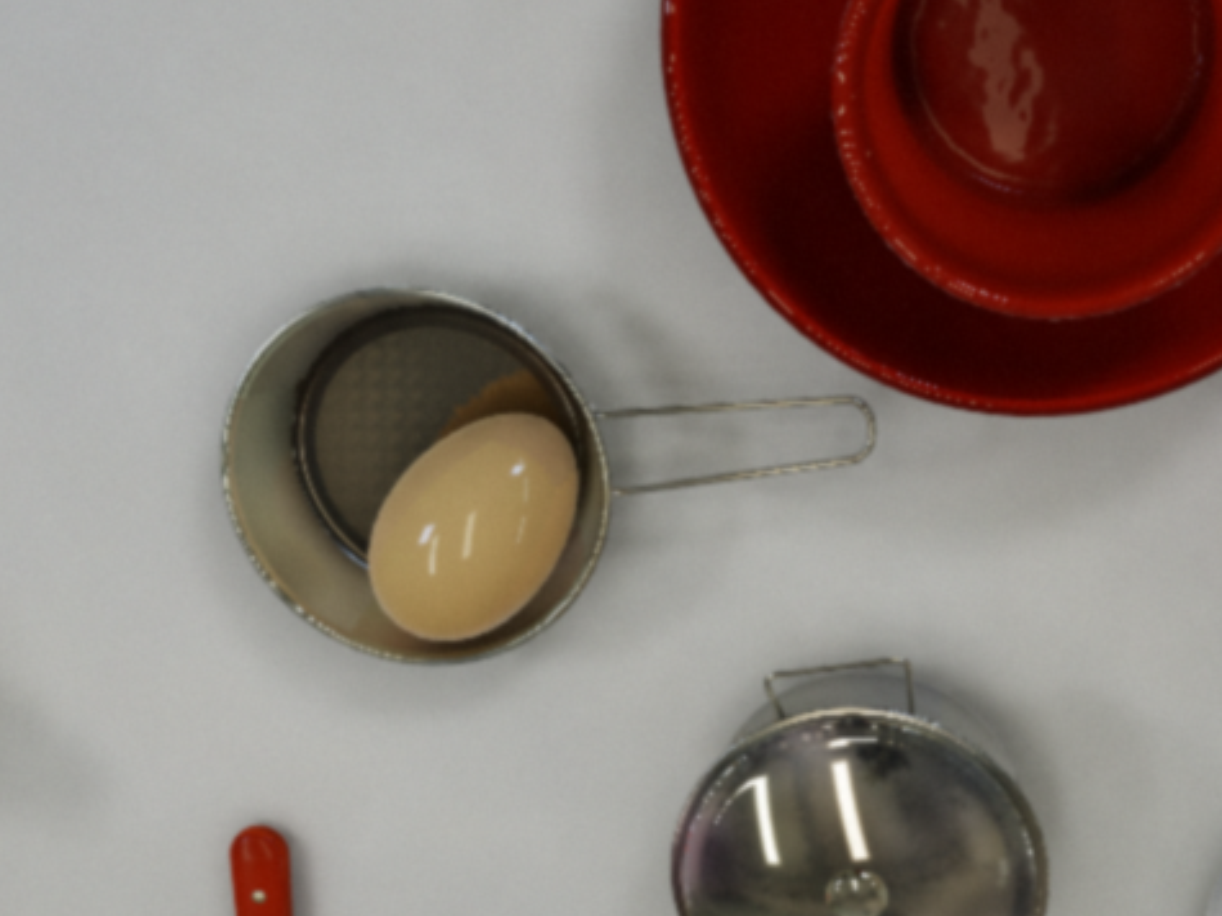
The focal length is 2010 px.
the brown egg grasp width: 4 cm
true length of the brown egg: 6 cm
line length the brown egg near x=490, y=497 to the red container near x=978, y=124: 15 cm
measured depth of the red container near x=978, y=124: 48 cm
